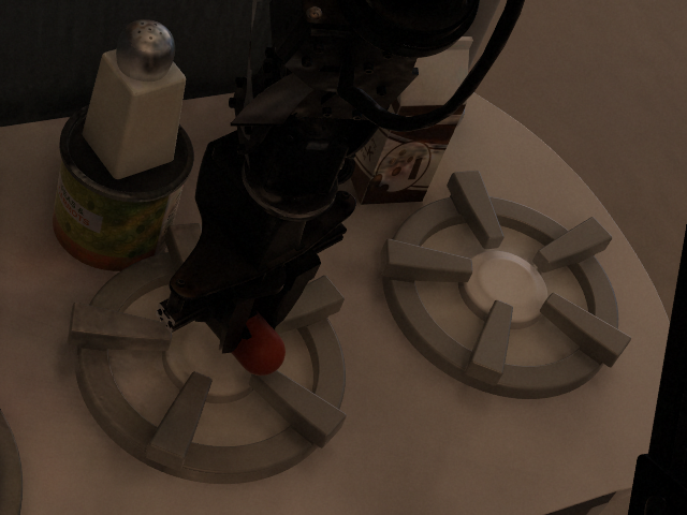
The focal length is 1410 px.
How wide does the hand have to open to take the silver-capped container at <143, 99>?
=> 4.2 centimetres
